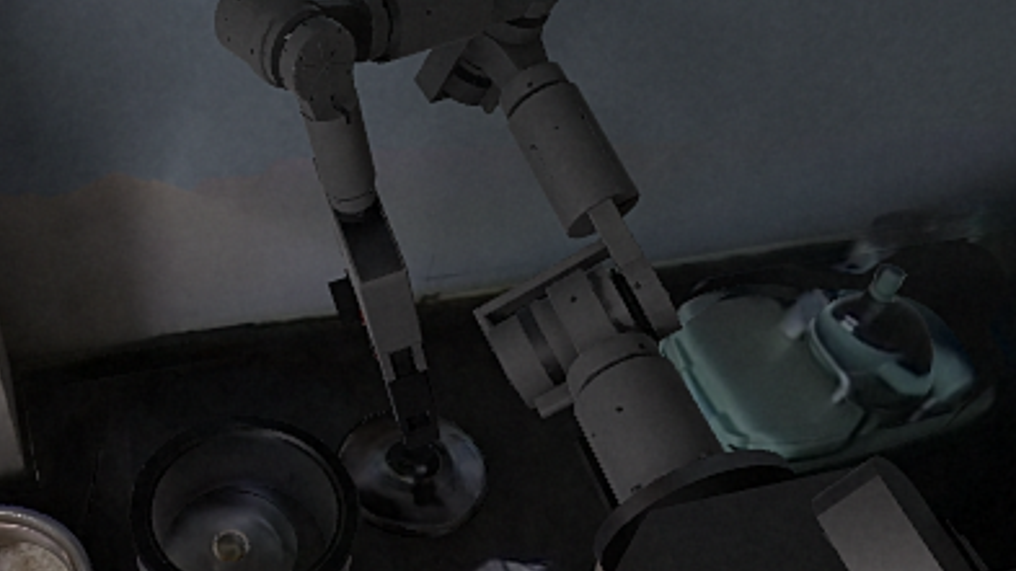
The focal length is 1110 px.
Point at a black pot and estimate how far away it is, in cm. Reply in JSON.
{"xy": [246, 520], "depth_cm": 125.1}
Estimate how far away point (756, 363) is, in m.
1.437
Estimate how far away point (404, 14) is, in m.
0.905
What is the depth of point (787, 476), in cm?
85.9
